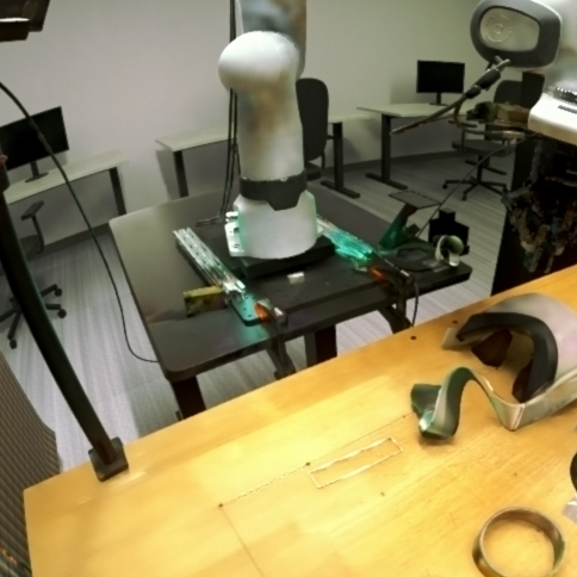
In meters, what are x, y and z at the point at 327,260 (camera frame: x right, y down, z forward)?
(0.074, -0.054, 0.893)

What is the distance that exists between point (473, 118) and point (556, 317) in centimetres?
26.8

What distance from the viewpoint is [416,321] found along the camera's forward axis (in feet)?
7.245

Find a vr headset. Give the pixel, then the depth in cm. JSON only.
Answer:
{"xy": [572, 371], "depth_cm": 45.1}

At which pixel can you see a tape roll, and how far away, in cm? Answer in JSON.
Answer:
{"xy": [478, 557], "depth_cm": 32.1}

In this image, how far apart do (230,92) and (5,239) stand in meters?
0.406

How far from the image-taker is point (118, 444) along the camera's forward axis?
0.501 meters

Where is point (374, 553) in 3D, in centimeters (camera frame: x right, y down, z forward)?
(7.2, 23.3, 35.5)

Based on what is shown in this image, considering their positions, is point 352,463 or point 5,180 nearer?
point 5,180

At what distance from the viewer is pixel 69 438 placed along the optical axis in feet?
5.744

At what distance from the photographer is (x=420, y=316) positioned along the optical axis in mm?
2243

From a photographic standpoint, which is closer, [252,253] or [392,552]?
[392,552]

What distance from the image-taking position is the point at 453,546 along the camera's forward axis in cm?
34.7

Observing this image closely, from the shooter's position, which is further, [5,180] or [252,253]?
[252,253]

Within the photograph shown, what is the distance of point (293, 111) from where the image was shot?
2.343 feet

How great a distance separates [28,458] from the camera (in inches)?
46.29

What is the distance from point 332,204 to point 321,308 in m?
0.540

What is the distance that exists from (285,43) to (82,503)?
66.5 centimetres

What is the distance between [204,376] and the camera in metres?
2.007
